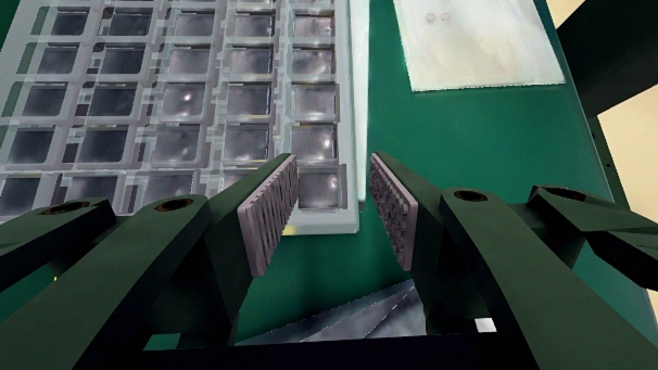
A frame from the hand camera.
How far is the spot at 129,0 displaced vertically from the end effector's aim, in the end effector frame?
102 millimetres up
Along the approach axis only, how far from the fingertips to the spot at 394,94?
Approximately 86 millimetres
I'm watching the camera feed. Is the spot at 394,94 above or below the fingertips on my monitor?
Above
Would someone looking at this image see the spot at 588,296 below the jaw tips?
Yes
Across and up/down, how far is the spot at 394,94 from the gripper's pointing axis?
51 millimetres right / 44 millimetres up
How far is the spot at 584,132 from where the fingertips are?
Approximately 220 millimetres
